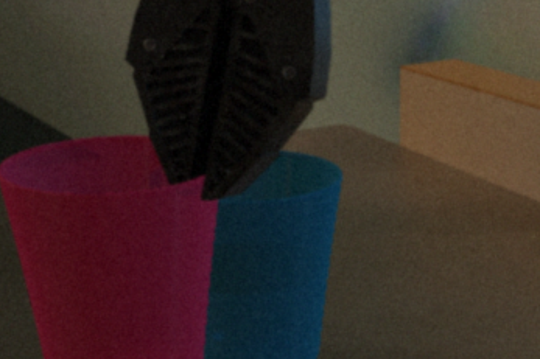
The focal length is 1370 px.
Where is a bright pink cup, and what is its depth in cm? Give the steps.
Pixel: (80, 257)
Opposite edges: (28, 292), (212, 245)
Apparent span = √((212 − 28)² + (292 − 245)²) = 190 px
Real span ≈ 6.6 cm
Distance = focal length × real span ÷ apparent span = 1370 × 6.6 ÷ 190 = 47.6 cm
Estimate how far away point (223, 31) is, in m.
0.460
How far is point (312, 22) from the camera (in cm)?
44.5
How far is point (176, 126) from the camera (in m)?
0.459
